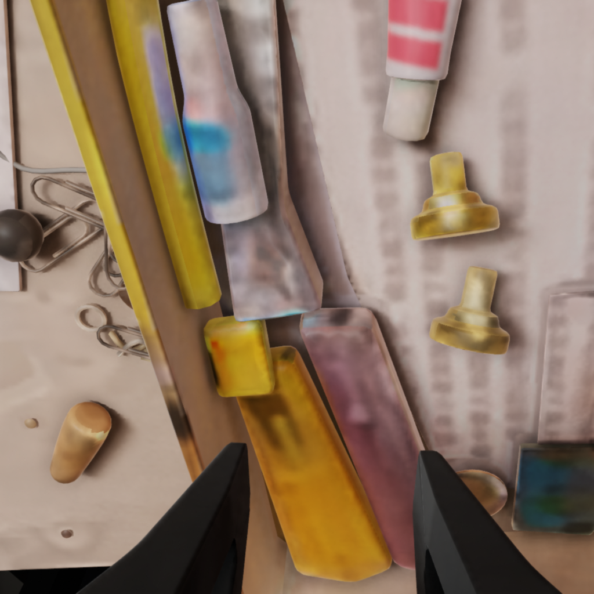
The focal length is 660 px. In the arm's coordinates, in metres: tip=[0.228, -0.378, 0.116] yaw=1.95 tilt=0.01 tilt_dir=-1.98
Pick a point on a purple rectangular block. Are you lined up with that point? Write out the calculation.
Purple rectangular block: at (359, 340)
Going straight down, the gripper lands at: (338, 295)
Offset right in the image ~ 0.005 m
Offset up in the image ~ -0.003 m
Image right, in the arm's axes = (cos(yaw), sin(yaw)) = (cos(1.95), sin(1.95)) = (-0.370, 0.929)
Image up, in the arm's axes = (-sin(yaw), cos(yaw)) = (-0.929, -0.370)
Move = offset right * image right + offset up * image up = 0.005 * (-0.370, 0.929) + (-0.003) * (-0.929, -0.370) = (0.001, 0.006) m
Target = tip + move = (0.228, -0.378) + (0.001, 0.006) = (0.229, -0.372) m
Distance to move = sqrt(0.001**2 + 0.006**2) = 0.006 m
Lined up (within 0.02 m)? 0.006 < 0.02, so yes
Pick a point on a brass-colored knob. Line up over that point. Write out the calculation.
Brass-colored knob: at (459, 328)
Going straight down, the gripper lands at: (338, 295)
Offset right in the image ~ 0.027 m
Offset up in the image ~ 0.003 m
Image right, in the arm's axes = (cos(yaw), sin(yaw)) = (cos(1.95), sin(1.95)) = (-0.370, 0.929)
Image up, in the arm's axes = (-sin(yaw), cos(yaw)) = (-0.929, -0.370)
Move = offset right * image right + offset up * image up = 0.027 * (-0.370, 0.929) + 0.003 * (-0.929, -0.370) = (-0.013, 0.024) m
Target = tip + move = (0.228, -0.378) + (-0.013, 0.024) = (0.215, -0.354) m
Distance to move = sqrt((-0.013)**2 + 0.024**2) = 0.027 m
Already lined up (within 0.02 m)? 0.027 >= 0.02, so no
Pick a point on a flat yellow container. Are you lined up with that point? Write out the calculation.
Flat yellow container: at (329, 504)
Going straight down, the gripper lands at: (338, 295)
Offset right in the image ~ 0.000 m
Offset up in the image ~ -0.054 m
Image right, in the arm's axes = (cos(yaw), sin(yaw)) = (cos(1.95), sin(1.95)) = (-0.370, 0.929)
Image up, in the arm's axes = (-sin(yaw), cos(yaw)) = (-0.929, -0.370)
Move = offset right * image right + offset up * image up = 0.000 * (-0.370, 0.929) + (-0.054) * (-0.929, -0.370) = (0.050, 0.020) m
Target = tip + move = (0.228, -0.378) + (0.050, 0.020) = (0.278, -0.358) m
Distance to move = sqrt(0.050**2 + 0.020**2) = 0.054 m
Lined up (within 0.02 m)? 0.054 >= 0.02, so no
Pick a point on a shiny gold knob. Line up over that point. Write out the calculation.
Shiny gold knob: at (471, 215)
Going straight down, the gripper lands at: (338, 295)
Offset right in the image ~ 0.026 m
Offset up in the image ~ 0.030 m
Image right, in the arm's axes = (cos(yaw), sin(yaw)) = (cos(1.95), sin(1.95)) = (-0.370, 0.929)
Image up, in the arm's axes = (-sin(yaw), cos(yaw)) = (-0.929, -0.370)
Move = offset right * image right + offset up * image up = 0.026 * (-0.370, 0.929) + 0.030 * (-0.929, -0.370) = (-0.037, 0.013) m
Target = tip + move = (0.228, -0.378) + (-0.037, 0.013) = (0.191, -0.365) m
Distance to move = sqrt((-0.037)**2 + 0.013**2) = 0.039 m
Already lined up (within 0.02 m)? 0.039 >= 0.02, so no
